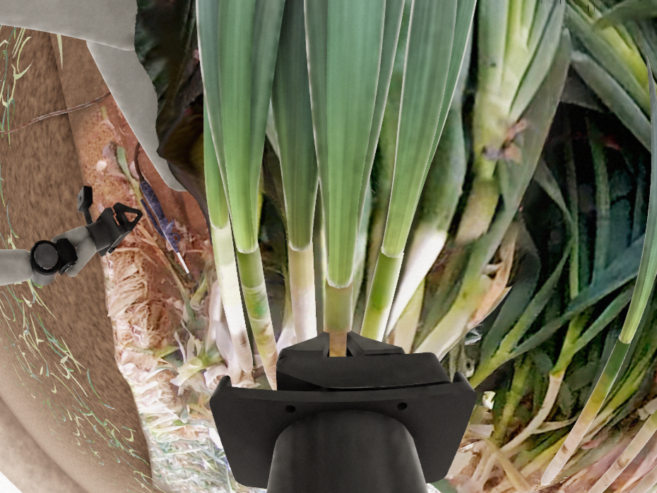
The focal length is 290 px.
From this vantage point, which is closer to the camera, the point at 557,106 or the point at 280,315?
the point at 557,106

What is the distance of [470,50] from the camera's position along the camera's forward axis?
0.417 ft

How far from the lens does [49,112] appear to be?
614 mm

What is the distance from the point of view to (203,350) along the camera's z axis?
40.8 centimetres

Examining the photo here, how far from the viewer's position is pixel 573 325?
0.715 feet

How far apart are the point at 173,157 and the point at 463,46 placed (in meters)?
0.200

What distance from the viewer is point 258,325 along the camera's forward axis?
9.15 inches

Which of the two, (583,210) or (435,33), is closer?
(435,33)

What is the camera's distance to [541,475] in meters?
0.253

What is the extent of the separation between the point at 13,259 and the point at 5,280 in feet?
0.120

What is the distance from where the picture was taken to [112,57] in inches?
14.34

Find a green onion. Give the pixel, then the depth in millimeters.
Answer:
(349, 69), 94 millimeters

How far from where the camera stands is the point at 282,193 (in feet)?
0.586

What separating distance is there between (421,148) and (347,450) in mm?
134

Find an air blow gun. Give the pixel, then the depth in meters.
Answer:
(166, 230), 0.645 meters

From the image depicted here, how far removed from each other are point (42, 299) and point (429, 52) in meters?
1.672

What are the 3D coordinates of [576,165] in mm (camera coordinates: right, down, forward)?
(218, -69, 188)

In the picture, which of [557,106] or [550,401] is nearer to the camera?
[557,106]

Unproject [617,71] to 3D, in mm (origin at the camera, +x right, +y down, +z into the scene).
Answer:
(222, -131, 116)
